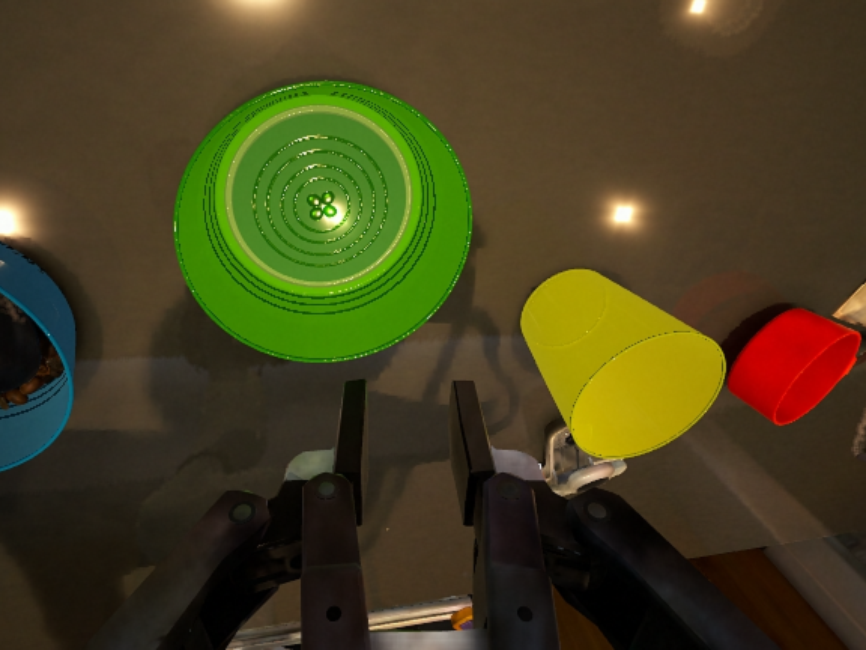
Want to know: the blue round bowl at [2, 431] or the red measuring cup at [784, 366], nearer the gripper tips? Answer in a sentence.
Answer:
Of the two candidates, the blue round bowl at [2, 431] and the red measuring cup at [784, 366], the one nearest the TCP is the blue round bowl.
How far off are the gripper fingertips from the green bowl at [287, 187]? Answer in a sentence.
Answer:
From the fingertips, the distance to the green bowl at [287, 187] comes to 12.5 cm.
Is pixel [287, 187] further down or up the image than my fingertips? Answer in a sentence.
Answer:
Pixel [287, 187] is further up in the image.
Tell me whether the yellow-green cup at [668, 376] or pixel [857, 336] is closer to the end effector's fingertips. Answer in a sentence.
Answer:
The jaws are nearer to one of the yellow-green cup at [668, 376] and pixel [857, 336], namely the yellow-green cup at [668, 376].
